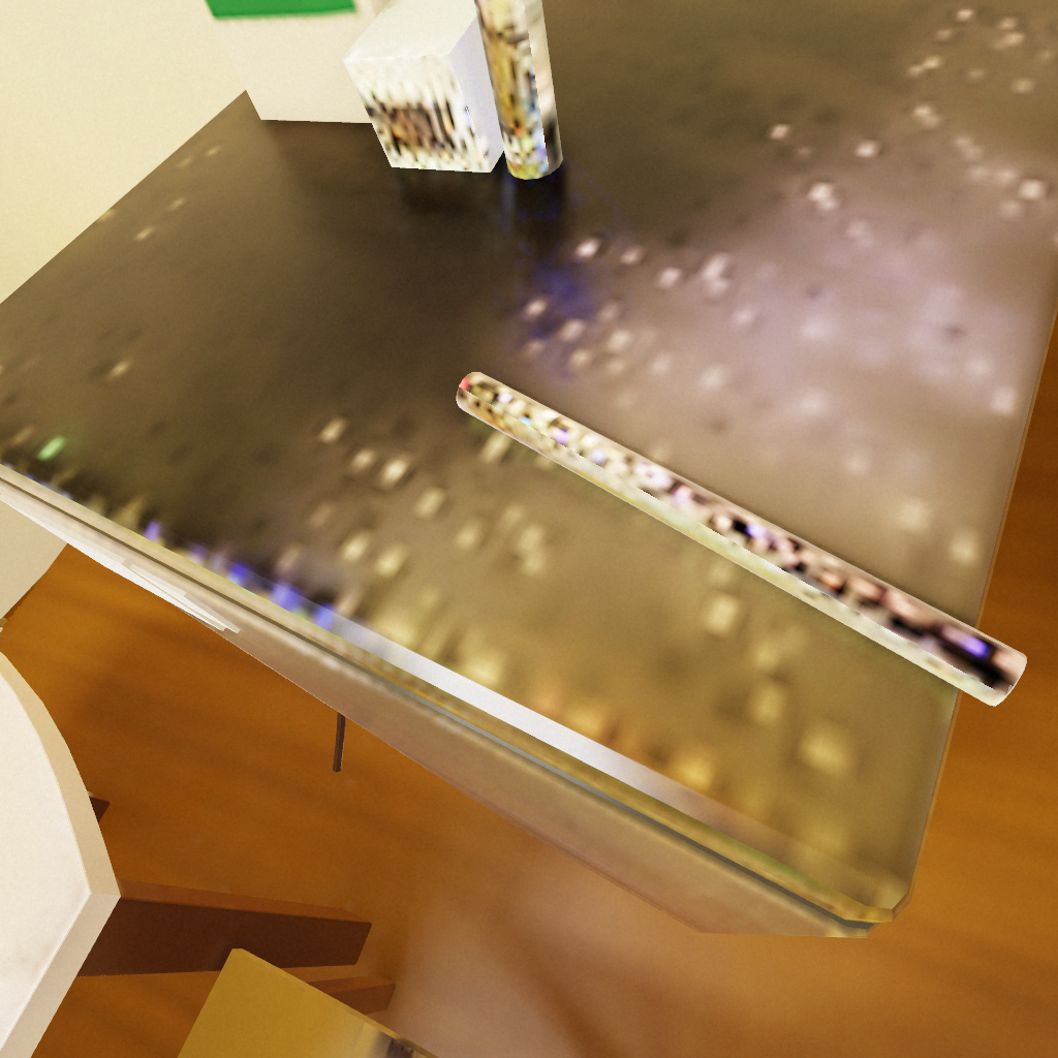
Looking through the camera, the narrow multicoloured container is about 20.0 centimetres away.
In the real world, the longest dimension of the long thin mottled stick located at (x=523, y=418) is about 12.1 centimetres.
